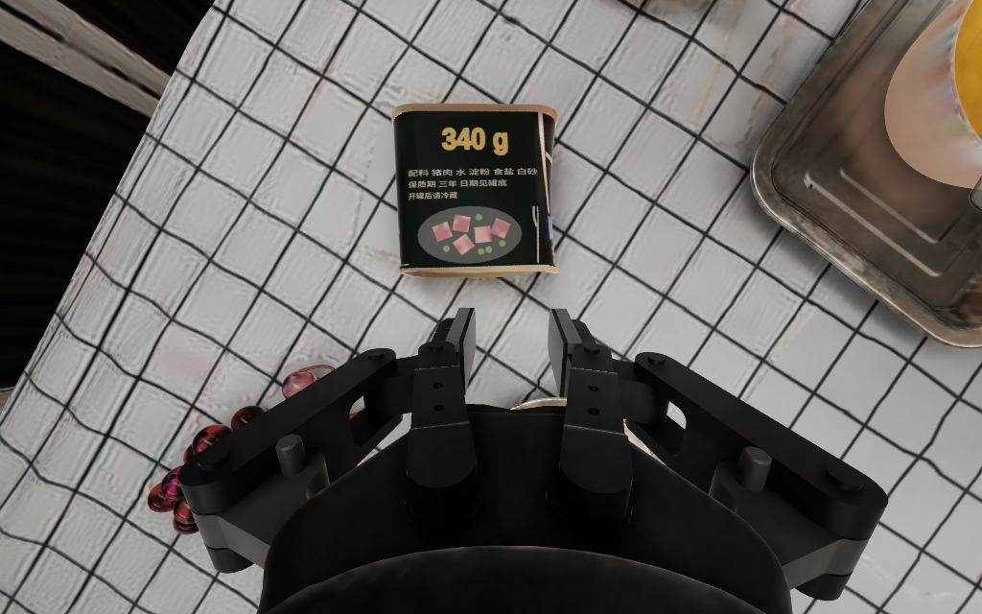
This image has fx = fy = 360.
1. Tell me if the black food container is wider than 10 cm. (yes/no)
no
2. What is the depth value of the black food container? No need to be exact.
19 cm
